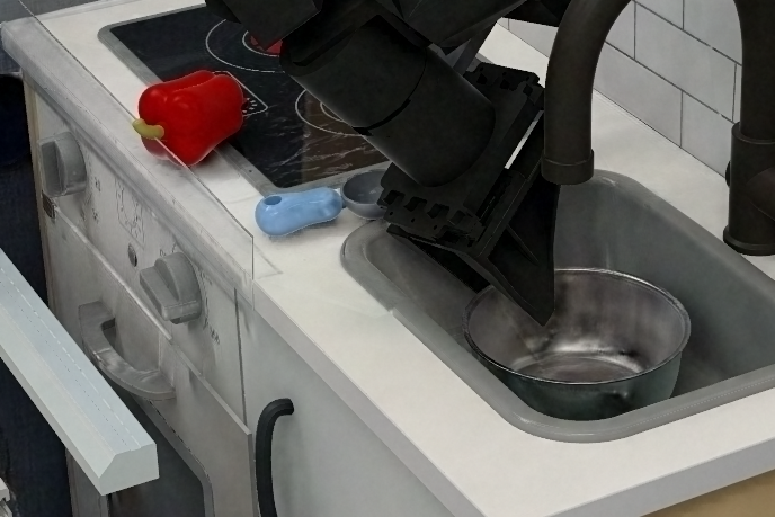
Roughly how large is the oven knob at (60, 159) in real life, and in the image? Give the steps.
True size ≈ 3.9 cm
Endpoints: (56, 134), (67, 194)
Apparent size = sqrt((67 - 56)^2 + (194 - 134)^2) = 61 px
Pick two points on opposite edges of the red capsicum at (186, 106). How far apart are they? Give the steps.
True size ≈ 4.6 cm
Endpoints: (167, 82), (217, 145)
Apparent size = sqrt((217 - 167)^2 + (145 - 82)^2) = 80 px
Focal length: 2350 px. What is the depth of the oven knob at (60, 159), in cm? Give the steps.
Distance from the camera = focal length * true size / apparent size = 2350 * 3.9 / 61 = 150.2 cm
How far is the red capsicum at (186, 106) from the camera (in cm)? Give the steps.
Distance from the camera = focal length * true size / apparent size = 2350 * 4.6 / 80 = 135.1 cm
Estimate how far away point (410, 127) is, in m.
1.18
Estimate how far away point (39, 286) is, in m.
1.74
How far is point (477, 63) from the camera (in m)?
1.46
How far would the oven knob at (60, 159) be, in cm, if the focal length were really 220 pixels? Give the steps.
Distance from the camera = focal length * true size / apparent size = 220 * 3.9 / 61 = 14.1 cm
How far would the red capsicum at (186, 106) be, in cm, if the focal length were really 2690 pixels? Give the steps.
Distance from the camera = focal length * true size / apparent size = 2690 * 4.6 / 80 = 154.7 cm
